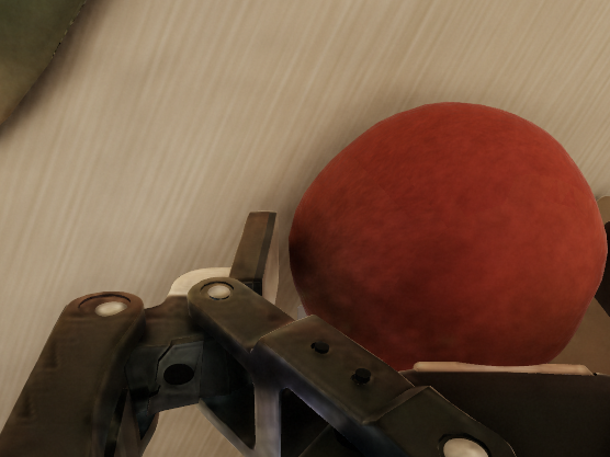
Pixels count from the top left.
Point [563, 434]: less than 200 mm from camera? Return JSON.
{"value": true}
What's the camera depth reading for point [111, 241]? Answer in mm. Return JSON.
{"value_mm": 169}
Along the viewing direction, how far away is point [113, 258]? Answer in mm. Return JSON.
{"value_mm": 172}
